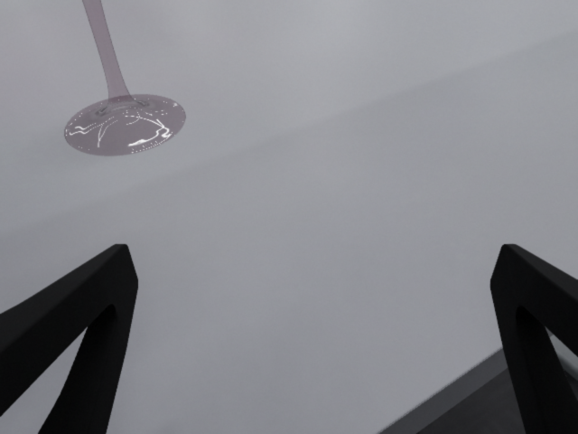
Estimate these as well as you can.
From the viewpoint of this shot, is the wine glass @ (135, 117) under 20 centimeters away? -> No
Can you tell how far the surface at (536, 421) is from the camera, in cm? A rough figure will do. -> 10 centimeters
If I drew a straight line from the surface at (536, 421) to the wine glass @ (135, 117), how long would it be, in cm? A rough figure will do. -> 26 centimeters
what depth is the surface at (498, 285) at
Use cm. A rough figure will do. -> 11 centimeters
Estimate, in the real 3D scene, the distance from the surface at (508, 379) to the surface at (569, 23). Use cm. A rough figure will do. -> 81 centimeters
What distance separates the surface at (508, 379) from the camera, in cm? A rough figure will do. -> 101 centimeters
